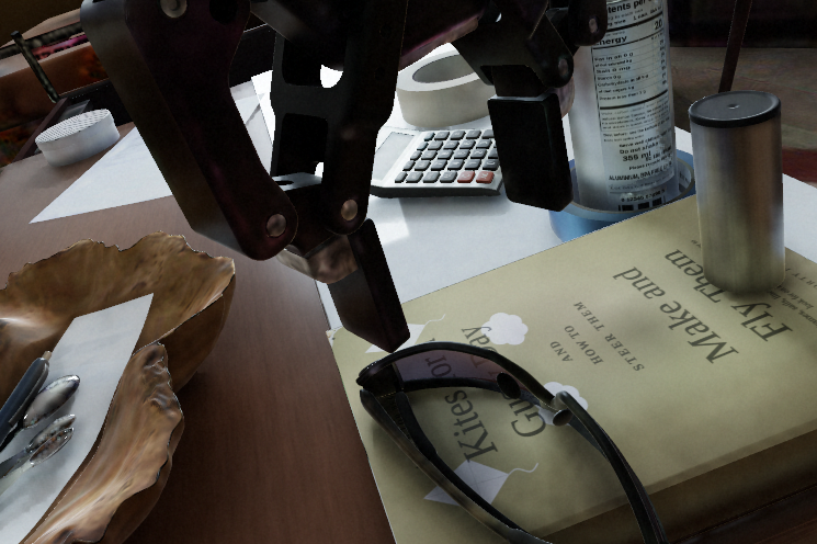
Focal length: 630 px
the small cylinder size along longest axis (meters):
0.09
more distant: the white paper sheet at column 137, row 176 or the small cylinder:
white paper sheet
